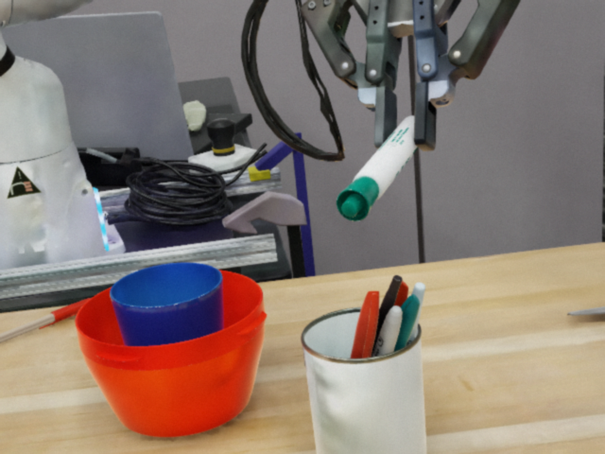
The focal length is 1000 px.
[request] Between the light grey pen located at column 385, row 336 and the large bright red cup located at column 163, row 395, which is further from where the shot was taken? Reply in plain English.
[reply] The large bright red cup, by depth.
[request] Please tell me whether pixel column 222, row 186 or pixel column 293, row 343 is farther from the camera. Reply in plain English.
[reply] That's pixel column 222, row 186.
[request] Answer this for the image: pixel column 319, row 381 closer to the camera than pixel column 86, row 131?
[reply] yes
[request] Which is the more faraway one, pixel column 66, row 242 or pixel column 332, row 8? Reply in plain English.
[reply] pixel column 66, row 242
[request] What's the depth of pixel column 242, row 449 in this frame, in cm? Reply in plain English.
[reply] 69.0 cm, roughly.
